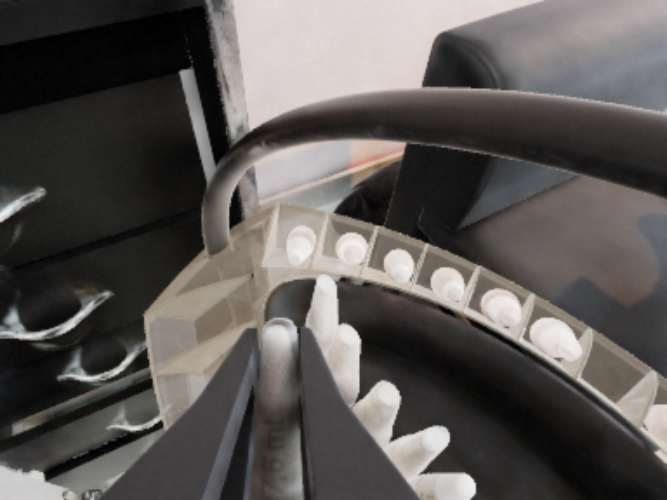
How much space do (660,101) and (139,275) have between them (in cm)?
85.6

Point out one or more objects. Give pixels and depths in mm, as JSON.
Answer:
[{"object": "polish bottle", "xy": [553, 335], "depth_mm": 253}]

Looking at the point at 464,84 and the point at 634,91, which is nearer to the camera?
the point at 464,84

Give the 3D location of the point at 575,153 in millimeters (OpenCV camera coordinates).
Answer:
(48, -19, 87)

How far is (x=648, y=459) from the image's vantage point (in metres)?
0.229

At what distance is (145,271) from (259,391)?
1.135ft

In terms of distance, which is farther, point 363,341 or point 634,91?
point 634,91

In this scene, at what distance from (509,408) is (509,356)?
0.126 feet

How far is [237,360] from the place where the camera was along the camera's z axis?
0.297 ft

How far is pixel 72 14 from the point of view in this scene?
214mm

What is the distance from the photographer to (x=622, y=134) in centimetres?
8.4

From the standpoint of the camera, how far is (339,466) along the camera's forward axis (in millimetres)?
62

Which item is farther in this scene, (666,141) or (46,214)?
(46,214)

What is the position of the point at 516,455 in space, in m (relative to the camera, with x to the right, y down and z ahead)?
(0.111, 0.126, 0.261)

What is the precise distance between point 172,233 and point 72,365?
242 millimetres

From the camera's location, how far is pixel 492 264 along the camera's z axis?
70.0cm

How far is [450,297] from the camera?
24.9 cm

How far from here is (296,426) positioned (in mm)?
108
